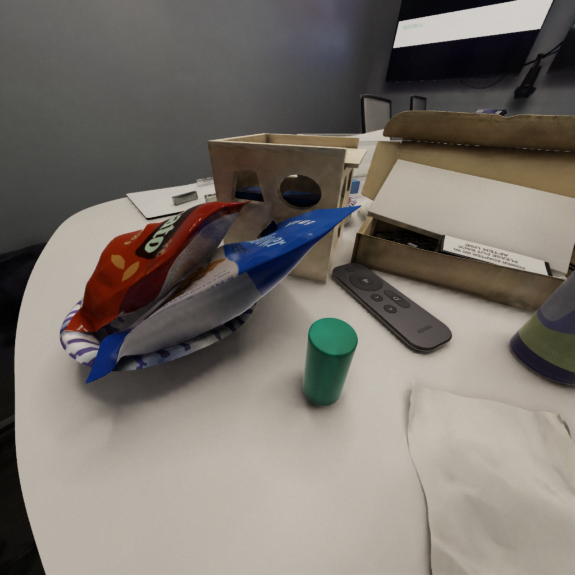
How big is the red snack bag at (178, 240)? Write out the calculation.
True size ≈ 13.7 cm
Opposite edges: (81, 303), (238, 202)
Apparent size = √((238 − 81)² + (303 − 202)²) = 187 px
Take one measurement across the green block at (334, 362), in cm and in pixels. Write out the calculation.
True size ≈ 2.8 cm
Opposite edges: (305, 359), (350, 364)
Apparent size = √((350 − 305)² + (364 − 359)²) = 45 px
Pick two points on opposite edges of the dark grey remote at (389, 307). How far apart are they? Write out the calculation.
True size ≈ 14.0 cm
Opposite edges: (334, 267), (441, 345)
Apparent size = √((441 − 334)² + (345 − 267)²) = 132 px
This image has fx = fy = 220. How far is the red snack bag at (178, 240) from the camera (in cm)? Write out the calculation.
Depth = focal length × true size / apparent size = 220 × 13.7 / 187 = 16.1 cm
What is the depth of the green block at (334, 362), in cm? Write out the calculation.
Depth = focal length × true size / apparent size = 220 × 2.8 / 45 = 13.7 cm
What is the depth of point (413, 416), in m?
0.156
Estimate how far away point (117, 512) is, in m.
0.117
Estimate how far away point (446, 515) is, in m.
0.116
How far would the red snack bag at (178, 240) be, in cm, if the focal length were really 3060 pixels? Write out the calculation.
Depth = focal length × true size / apparent size = 3060 × 13.7 / 187 = 224.2 cm
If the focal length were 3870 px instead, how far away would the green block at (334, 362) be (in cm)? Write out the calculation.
Depth = focal length × true size / apparent size = 3870 × 2.8 / 45 = 240.8 cm
